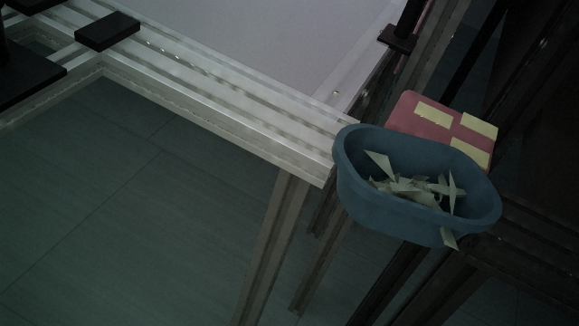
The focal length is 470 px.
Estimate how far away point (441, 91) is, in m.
2.095
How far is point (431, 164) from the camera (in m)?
0.427
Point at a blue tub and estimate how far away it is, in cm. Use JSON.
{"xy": [383, 188], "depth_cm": 39.1}
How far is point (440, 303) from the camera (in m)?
0.529
